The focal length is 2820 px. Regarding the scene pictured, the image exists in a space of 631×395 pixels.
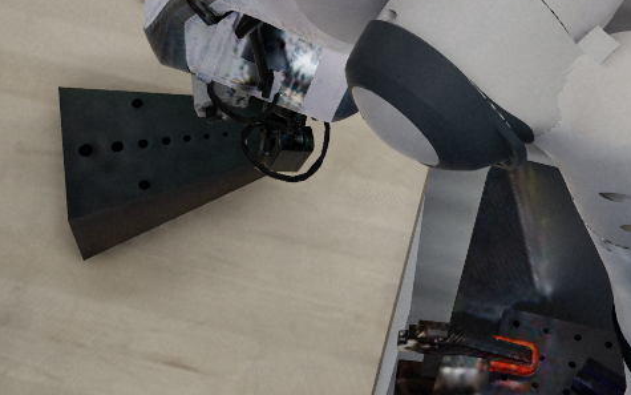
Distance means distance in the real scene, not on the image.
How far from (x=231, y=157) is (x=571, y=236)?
28.9 centimetres

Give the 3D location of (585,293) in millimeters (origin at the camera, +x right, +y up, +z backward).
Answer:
(221, -78, -2312)

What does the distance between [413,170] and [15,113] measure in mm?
344

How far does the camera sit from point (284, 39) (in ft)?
6.58

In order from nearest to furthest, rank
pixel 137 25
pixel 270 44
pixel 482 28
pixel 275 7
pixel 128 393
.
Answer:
pixel 482 28
pixel 275 7
pixel 270 44
pixel 128 393
pixel 137 25

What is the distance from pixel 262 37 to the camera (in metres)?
2.01

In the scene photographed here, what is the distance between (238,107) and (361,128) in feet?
0.93

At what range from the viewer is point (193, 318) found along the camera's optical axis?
2323mm

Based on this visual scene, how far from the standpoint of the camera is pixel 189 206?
7.662 ft

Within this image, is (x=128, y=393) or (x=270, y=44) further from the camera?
(x=128, y=393)

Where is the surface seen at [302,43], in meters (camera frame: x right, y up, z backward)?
(-0.009, 0.110, -2.007)

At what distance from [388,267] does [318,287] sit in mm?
62

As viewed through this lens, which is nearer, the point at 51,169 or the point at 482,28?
the point at 482,28

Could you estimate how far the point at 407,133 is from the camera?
1.64m

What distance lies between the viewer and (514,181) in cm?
236.0

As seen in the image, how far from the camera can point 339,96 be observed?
2.02 m

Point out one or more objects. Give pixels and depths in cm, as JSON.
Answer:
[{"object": "black stand", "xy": [153, 144], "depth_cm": 233.7}]

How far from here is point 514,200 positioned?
2352mm
